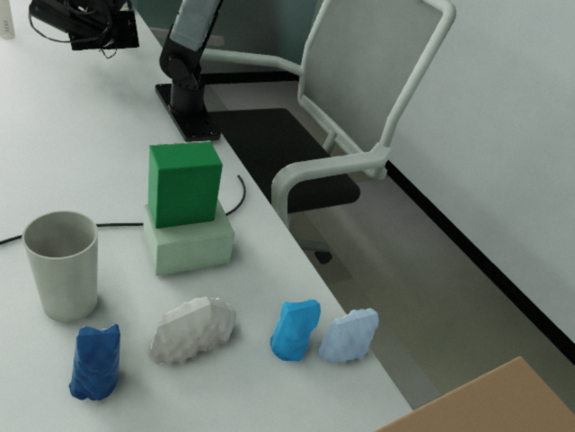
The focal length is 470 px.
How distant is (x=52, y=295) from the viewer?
51.0 centimetres

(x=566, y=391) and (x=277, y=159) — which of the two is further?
(x=566, y=391)

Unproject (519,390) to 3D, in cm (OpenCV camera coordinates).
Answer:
(16.6, 12.4, 33.6)

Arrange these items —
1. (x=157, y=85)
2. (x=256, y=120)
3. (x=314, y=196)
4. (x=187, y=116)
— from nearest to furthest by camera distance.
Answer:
1. (x=187, y=116)
2. (x=157, y=85)
3. (x=314, y=196)
4. (x=256, y=120)

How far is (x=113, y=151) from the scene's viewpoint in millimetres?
800

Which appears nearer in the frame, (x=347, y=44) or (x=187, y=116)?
(x=187, y=116)

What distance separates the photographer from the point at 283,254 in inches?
27.77

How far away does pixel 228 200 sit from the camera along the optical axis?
770 mm

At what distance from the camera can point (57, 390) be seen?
0.489m

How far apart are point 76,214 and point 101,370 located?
0.561 ft

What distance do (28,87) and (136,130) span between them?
22.9cm

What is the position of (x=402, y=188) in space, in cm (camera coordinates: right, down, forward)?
(54.2, -13.0, 223.1)

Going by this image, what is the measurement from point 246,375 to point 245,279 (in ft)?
0.475

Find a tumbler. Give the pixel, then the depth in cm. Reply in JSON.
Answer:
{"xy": [74, 248], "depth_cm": 55.3}

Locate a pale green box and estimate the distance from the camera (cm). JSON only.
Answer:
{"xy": [193, 240], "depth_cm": 60.6}

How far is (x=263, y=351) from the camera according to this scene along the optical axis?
575mm

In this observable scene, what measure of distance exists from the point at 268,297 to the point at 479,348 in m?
1.236

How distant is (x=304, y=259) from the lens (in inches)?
27.81

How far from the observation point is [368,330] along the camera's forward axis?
571 mm
